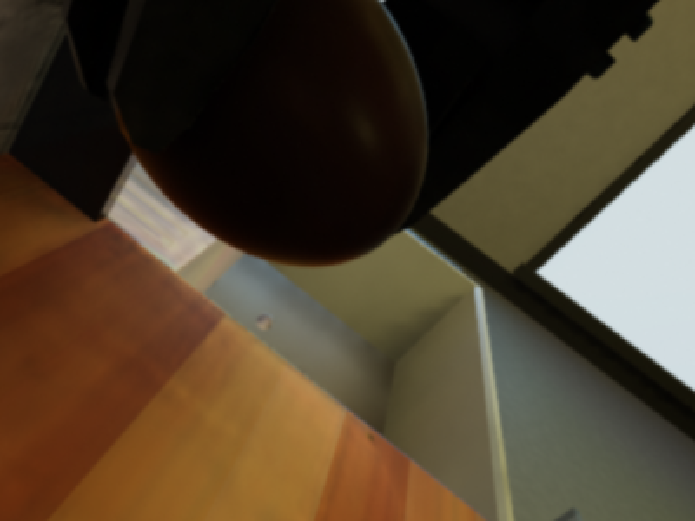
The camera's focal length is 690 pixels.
Find the distance between the spot at (468,52) and the camera. I need it in mm. Answer in JSON. Answer: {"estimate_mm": 107}
Which has the larger distance to the camera, the spot at (84,47) or the spot at (39,315)? Answer in JSON. Answer: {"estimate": "spot at (39,315)"}
distance from camera to the spot at (468,466)? I need it in mm. Answer in JSON. Answer: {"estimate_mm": 356}
